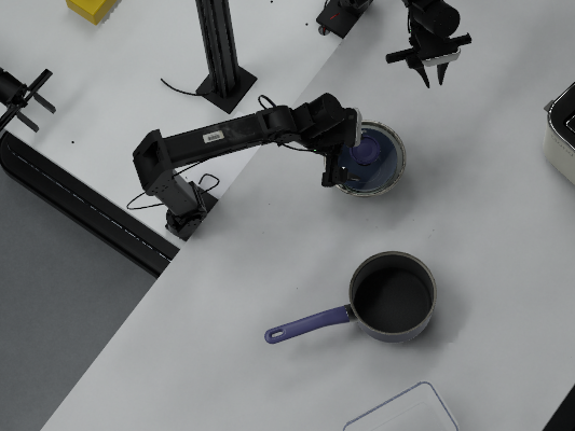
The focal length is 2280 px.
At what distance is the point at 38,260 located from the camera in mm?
5416

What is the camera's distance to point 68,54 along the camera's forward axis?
4.794 m

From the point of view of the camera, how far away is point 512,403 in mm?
4481

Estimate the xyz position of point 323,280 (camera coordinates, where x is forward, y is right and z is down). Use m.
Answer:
(4.582, 0.072, 0.131)

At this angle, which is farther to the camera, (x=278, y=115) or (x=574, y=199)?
(x=574, y=199)

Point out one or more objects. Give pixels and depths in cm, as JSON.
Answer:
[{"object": "saucepan", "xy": [389, 307], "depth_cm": 455.3}]

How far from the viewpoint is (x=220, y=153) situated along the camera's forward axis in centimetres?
426.1

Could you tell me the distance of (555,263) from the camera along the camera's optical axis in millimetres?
4574

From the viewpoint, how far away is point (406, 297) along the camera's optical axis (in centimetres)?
455.9

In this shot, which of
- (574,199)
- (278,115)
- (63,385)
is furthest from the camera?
(63,385)

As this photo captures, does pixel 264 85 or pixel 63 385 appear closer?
pixel 264 85

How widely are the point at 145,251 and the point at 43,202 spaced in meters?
0.315

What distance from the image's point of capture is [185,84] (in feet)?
15.618

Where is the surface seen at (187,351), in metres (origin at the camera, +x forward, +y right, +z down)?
(4.544, -0.200, 0.273)

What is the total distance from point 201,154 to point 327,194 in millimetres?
475

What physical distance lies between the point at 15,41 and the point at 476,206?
1.037m

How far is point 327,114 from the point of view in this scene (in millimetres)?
4290

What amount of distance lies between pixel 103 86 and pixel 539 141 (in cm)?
91.7
